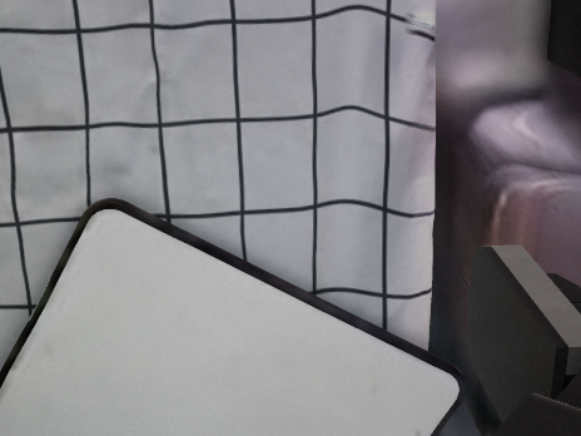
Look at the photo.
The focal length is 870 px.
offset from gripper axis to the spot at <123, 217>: 4.9 centimeters to the left / 8.8 centimeters down.
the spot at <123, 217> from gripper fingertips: 28.8 centimeters.
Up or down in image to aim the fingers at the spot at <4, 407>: Down.
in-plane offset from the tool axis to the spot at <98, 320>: 6.4 centimeters to the left / 14.5 centimeters down.
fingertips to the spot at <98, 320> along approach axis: 26.9 centimeters.
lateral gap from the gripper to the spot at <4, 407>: 11.8 centimeters to the left.
